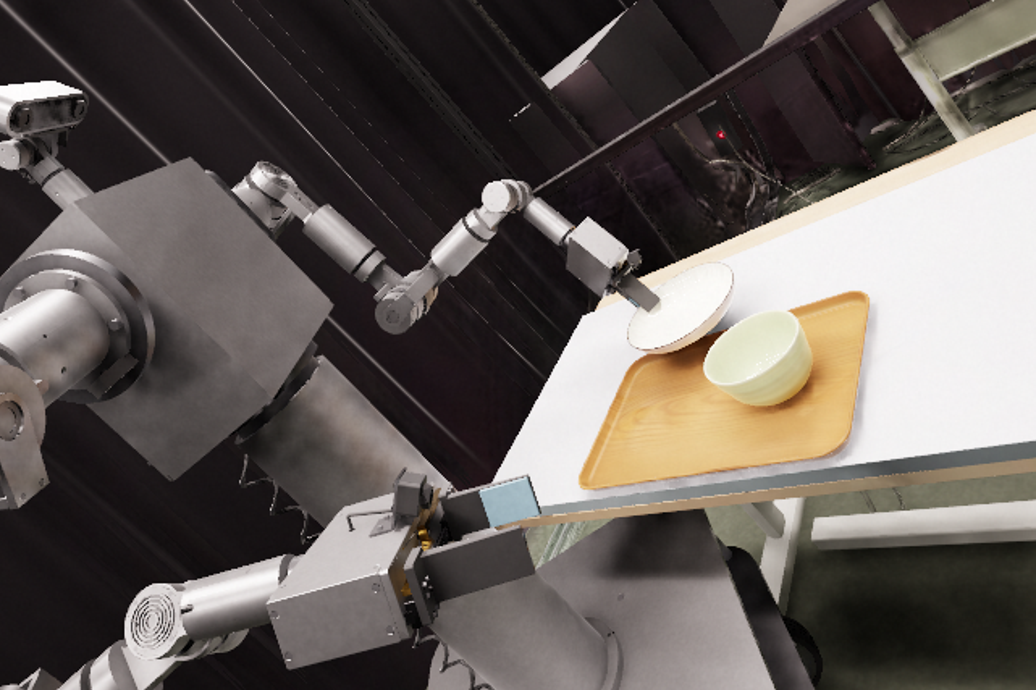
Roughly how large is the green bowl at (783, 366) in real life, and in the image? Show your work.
Actual size ≈ 11.0 cm
Opposite edges: (716, 384), (806, 339)
Size in the image = √((806 − 716)² + (384 − 339)²) = 101 px
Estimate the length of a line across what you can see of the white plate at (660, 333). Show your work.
Actual size ≈ 17.7 cm
Opposite edges: (641, 351), (727, 265)
Size in the image = √((727 − 641)² + (351 − 265)²) = 122 px
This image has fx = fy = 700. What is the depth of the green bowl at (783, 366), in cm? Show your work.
Depth = focal length × actual size / size in the image = 700 × 11.0 / 101 = 76.2 cm
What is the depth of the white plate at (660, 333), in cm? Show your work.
Depth = focal length × actual size / size in the image = 700 × 17.7 / 122 = 101.6 cm
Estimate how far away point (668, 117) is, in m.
1.95
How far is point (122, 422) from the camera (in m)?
0.80
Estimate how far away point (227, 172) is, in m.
2.07
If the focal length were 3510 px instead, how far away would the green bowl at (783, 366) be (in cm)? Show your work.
Depth = focal length × actual size / size in the image = 3510 × 11.0 / 101 = 382.3 cm
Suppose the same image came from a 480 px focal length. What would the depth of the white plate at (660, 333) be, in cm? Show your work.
Depth = focal length × actual size / size in the image = 480 × 17.7 / 122 = 69.6 cm
